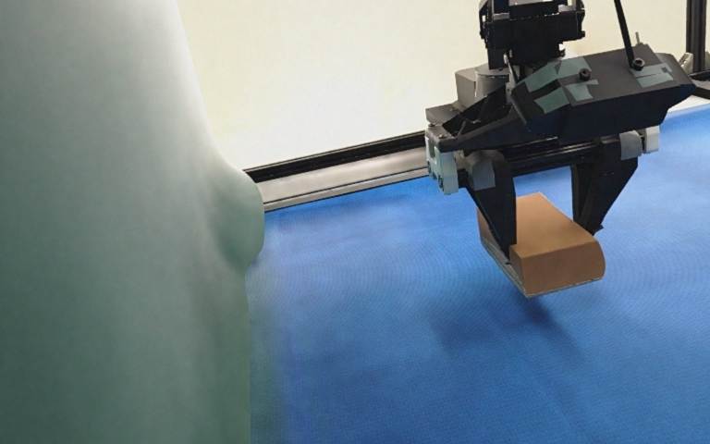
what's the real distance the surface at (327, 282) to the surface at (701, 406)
approximately 32.6 centimeters
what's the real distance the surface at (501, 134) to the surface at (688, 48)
approximately 73.8 centimeters
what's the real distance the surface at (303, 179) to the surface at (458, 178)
approximately 49.8 centimeters
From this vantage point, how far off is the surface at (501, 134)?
approximately 41.3 centimeters
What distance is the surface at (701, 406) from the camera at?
approximately 38.7 centimeters
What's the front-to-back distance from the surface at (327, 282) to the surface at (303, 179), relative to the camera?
approximately 29.6 centimeters
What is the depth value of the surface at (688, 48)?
approximately 99.1 centimeters
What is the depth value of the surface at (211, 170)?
approximately 75.8 centimeters
